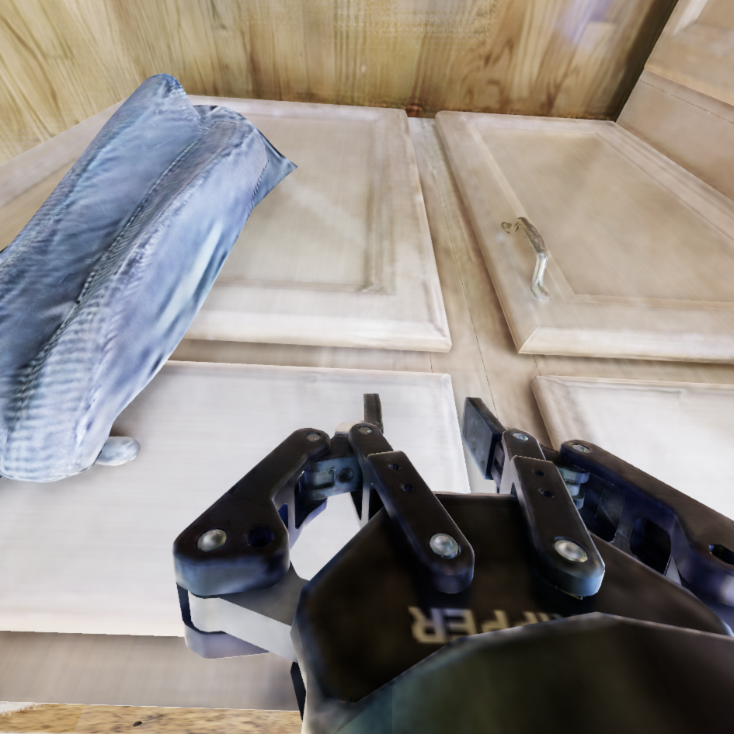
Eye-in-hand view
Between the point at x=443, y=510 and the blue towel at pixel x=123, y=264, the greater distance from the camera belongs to the blue towel at pixel x=123, y=264.
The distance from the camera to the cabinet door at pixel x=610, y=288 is 28.4 cm.
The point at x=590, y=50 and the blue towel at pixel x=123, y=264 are 90.4 cm apart.
